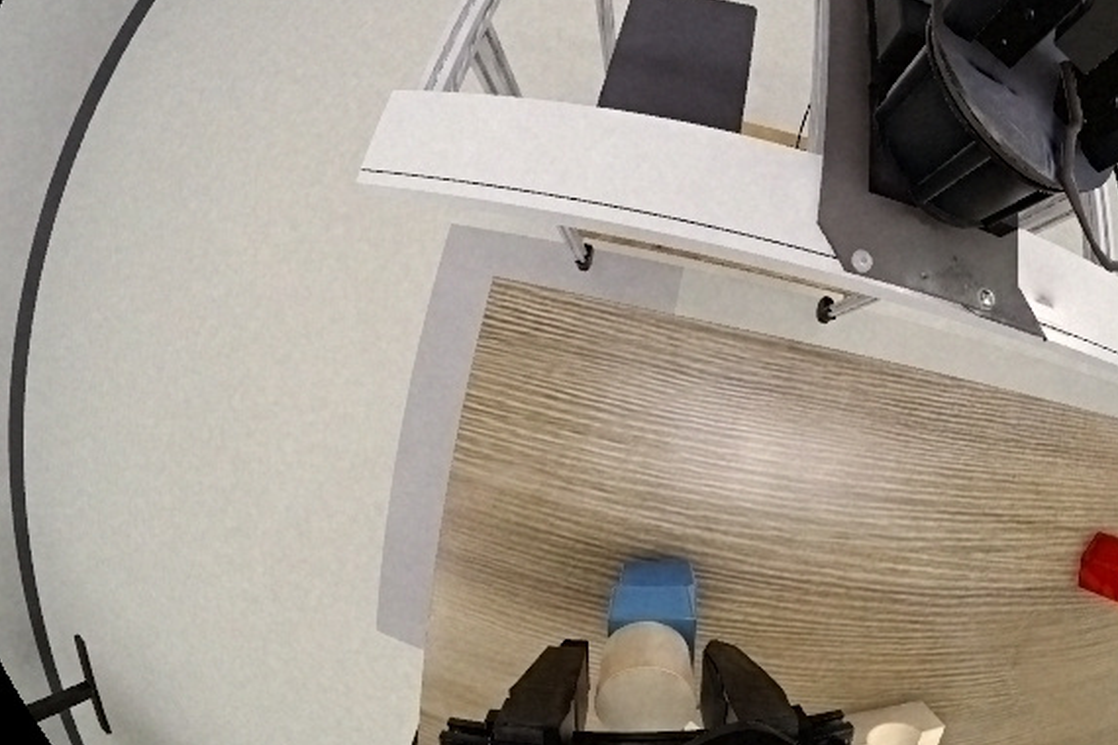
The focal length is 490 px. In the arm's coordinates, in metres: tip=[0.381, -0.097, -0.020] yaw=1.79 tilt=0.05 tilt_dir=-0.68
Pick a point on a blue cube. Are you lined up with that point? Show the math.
Blue cube: at (685, 575)
Going straight down, the gripper lands at: (644, 659)
Offset right in the picture ≈ 0.016 m
Offset up in the picture ≈ 0.017 m
Picture right, in the arm's axes = (cos(yaw), sin(yaw)) = (cos(1.79), sin(1.79)) = (-0.217, 0.976)
Picture up, in the arm's axes = (-sin(yaw), cos(yaw)) = (-0.976, -0.217)
Move = offset right · picture right + offset up · picture up = 0.016 · (-0.217, 0.976) + 0.017 · (-0.976, -0.217) = (-0.020, 0.012) m
Target = tip + move = (0.381, -0.097) + (-0.020, 0.012) = (0.361, -0.085) m
Distance to move = √((-0.020)² + 0.012²) = 0.023 m
Lined up (within 0.02 m)? 0.023 ≥ 0.02, so no
